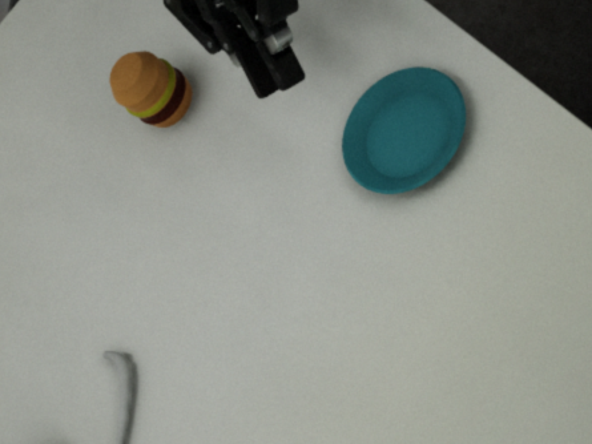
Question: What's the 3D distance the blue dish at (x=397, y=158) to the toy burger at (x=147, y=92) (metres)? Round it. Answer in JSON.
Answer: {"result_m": 0.22}

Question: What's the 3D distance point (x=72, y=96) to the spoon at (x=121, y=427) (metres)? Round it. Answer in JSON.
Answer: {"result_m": 0.34}

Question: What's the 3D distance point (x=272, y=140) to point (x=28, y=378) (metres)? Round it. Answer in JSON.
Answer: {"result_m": 0.29}

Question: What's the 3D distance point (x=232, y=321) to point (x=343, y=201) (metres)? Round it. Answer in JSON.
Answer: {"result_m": 0.12}

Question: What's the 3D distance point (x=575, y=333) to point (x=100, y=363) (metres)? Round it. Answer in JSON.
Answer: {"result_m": 0.38}

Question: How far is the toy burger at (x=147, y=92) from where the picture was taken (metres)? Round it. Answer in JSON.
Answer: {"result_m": 0.77}

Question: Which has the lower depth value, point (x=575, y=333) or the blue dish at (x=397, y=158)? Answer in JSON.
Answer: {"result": "point (x=575, y=333)"}

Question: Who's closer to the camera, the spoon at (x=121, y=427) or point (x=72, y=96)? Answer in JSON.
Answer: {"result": "spoon at (x=121, y=427)"}

